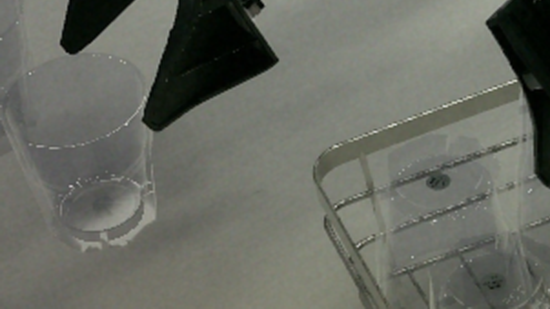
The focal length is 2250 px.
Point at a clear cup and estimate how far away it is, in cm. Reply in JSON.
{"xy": [68, 157], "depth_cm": 124.0}
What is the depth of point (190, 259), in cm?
128.9
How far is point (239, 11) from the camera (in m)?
1.224
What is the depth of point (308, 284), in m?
1.264
